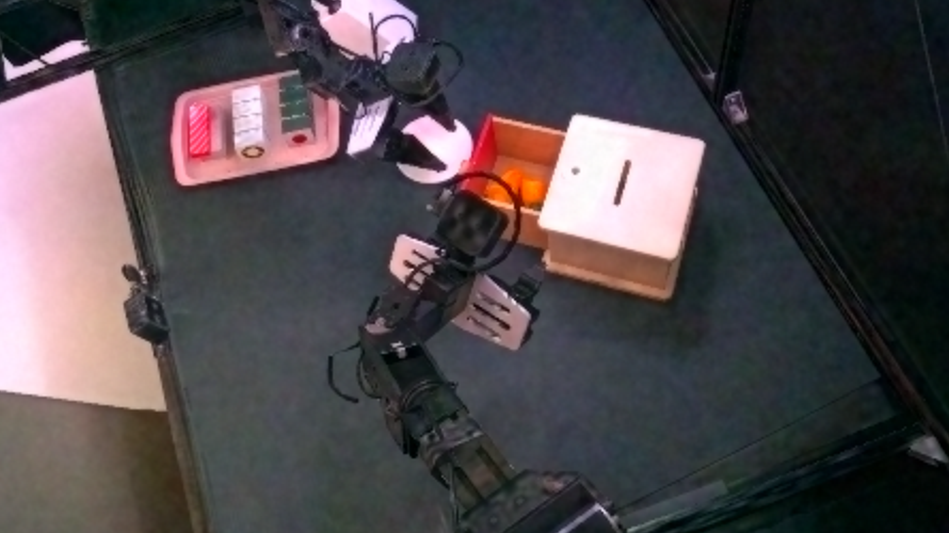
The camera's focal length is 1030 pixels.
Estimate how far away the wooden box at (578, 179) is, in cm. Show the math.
Real span ~ 18.5 cm
Opposite edges: (556, 272), (593, 117)
Span in pixels = sqrt((593 - 556)**2 + (272 - 117)**2) = 159 px
Depth = focal length * real span / span in pixels = 1030 * 18.5 / 159 = 119.8 cm
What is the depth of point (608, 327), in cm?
116.3
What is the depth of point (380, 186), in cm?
130.1
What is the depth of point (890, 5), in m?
0.859
